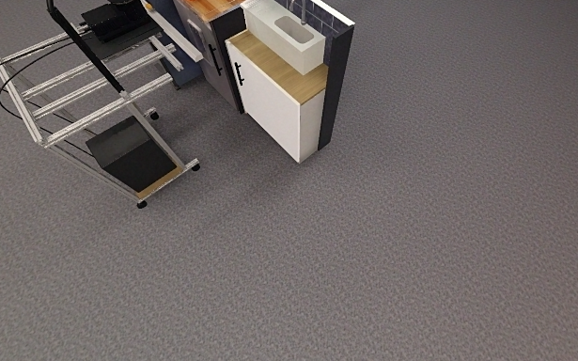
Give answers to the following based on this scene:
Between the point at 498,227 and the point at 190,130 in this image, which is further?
the point at 190,130

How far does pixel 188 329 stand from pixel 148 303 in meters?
0.209

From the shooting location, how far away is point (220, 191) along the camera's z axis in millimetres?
1343

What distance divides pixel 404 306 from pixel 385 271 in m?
0.149

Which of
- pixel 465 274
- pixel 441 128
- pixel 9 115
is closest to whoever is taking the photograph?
pixel 465 274

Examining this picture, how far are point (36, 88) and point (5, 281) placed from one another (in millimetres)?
888

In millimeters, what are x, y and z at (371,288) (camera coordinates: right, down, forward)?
(366, 463, 1137)

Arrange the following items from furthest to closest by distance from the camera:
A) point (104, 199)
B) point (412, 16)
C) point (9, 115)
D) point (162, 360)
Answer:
point (412, 16) → point (9, 115) → point (104, 199) → point (162, 360)

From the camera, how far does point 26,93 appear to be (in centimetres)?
87.6

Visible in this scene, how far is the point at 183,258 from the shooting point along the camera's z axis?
1220mm

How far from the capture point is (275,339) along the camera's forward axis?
3.542 feet

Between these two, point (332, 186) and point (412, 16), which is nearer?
point (332, 186)

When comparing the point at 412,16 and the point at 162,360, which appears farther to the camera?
the point at 412,16

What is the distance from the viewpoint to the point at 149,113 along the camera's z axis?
1.478 m

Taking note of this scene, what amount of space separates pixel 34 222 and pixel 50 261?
23.2 cm

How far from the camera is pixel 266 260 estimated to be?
3.937 feet

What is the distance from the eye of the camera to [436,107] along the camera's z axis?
1509 millimetres

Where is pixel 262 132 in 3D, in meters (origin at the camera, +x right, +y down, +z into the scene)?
(-0.140, -0.279, 1.478)

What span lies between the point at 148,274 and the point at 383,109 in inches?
58.64

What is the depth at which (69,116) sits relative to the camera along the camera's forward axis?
1211 mm

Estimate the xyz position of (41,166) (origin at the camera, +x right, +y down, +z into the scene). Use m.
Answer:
(-1.286, -0.077, 1.435)

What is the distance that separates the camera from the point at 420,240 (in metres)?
1.207

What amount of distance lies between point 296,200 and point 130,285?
809 mm
